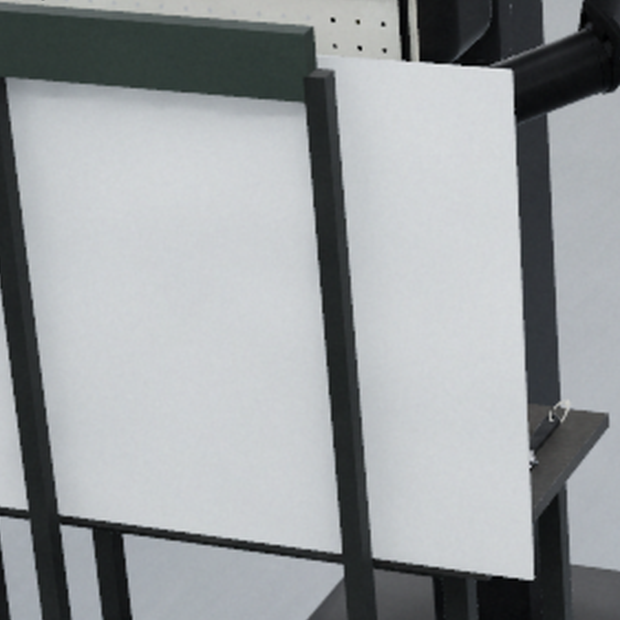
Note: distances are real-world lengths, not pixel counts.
the spot at (396, 131) distance from the spot at (65, 120)	0.4 meters
the spot at (488, 272) observed depth	3.7 meters
camera-to-spot at (65, 120) distance	3.8 meters
estimated depth of the spot at (316, 398)	3.8 meters
Distance (the spot at (115, 274), the spot at (316, 398))	0.3 meters
